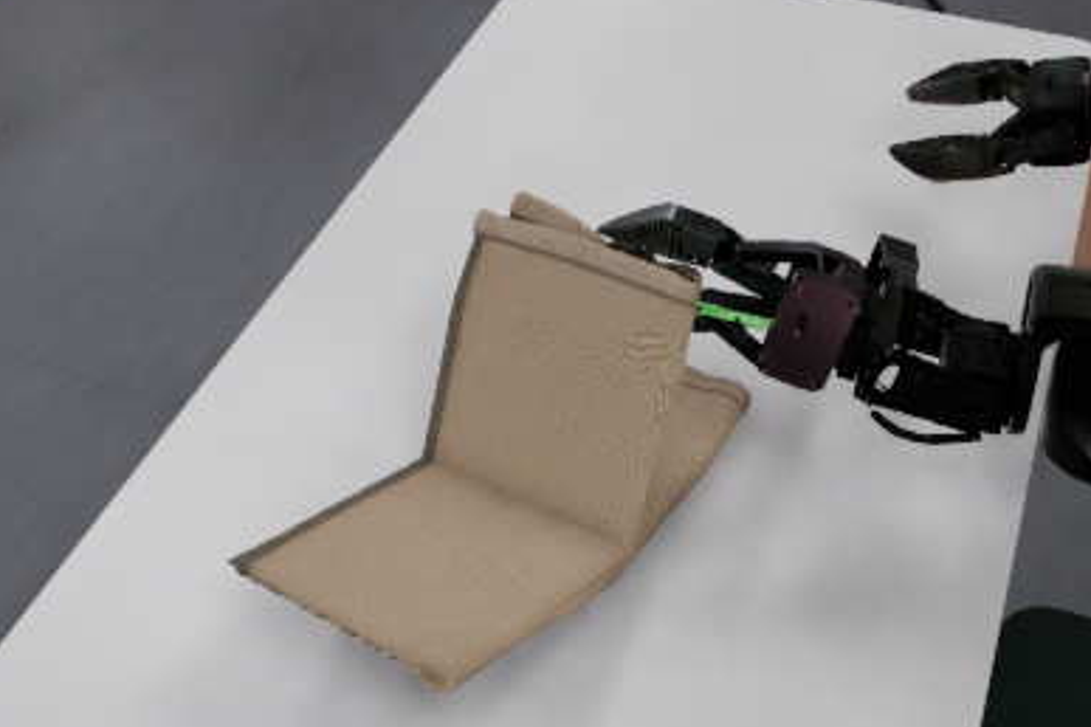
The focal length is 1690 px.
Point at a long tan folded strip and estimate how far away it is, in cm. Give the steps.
Pixel: (553, 302)
Opposite edges: (372, 647), (654, 256)
Span in pixels = sqrt((654 - 372)^2 + (647 - 256)^2) = 482 px
Actual span ≈ 30.7 cm
Distance = focal length * actual span / span in pixels = 1690 * 30.7 / 482 = 107.6 cm
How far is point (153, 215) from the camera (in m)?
2.773
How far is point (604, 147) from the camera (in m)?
1.515
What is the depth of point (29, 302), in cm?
259.8
